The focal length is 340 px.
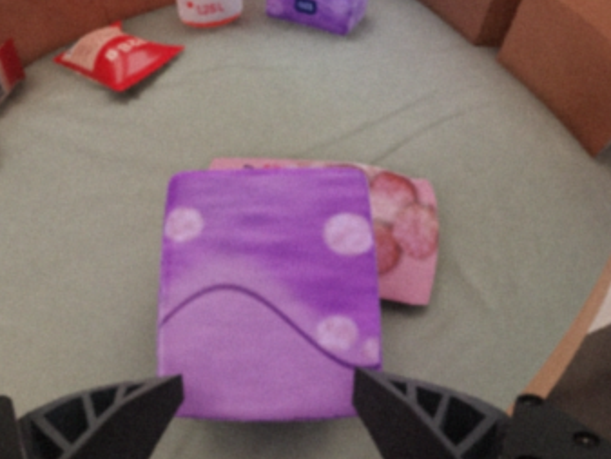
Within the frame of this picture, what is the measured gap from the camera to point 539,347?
0.218 metres

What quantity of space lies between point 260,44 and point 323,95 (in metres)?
0.123

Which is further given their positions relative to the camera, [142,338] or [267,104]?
[267,104]

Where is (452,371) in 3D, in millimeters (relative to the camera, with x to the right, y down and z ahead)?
(102, 95, 206)

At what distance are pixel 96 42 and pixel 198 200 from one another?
0.319 m

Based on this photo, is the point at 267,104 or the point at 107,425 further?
the point at 267,104

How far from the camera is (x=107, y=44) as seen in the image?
0.995 feet

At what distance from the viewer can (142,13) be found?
420 mm

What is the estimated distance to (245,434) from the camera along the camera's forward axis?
6.95 inches

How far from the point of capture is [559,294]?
24.2 centimetres

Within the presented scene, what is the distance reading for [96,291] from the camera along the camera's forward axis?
21.0cm

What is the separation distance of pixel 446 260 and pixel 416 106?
17.7 centimetres

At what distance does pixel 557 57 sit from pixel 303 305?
464mm

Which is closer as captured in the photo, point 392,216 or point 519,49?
point 392,216

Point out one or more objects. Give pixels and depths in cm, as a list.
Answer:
- red snack bag [95,58]: 30.4 cm
- purple pack [338,9]: 36.6 cm
- brown cardboard box [602,82]: 28.5 cm

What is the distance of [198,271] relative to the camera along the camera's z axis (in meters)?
0.140

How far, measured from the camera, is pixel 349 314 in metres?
0.139

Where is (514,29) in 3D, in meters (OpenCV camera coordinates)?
(0.302, -0.279, 0.369)
